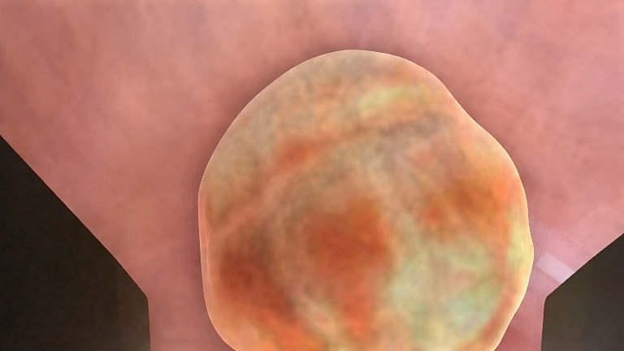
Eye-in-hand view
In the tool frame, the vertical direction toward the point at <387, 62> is up.
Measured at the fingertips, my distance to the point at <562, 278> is 81mm.
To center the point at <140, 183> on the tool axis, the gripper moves 50mm left and 21mm up.
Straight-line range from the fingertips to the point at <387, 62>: 54mm.
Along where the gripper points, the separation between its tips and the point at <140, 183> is 35mm.
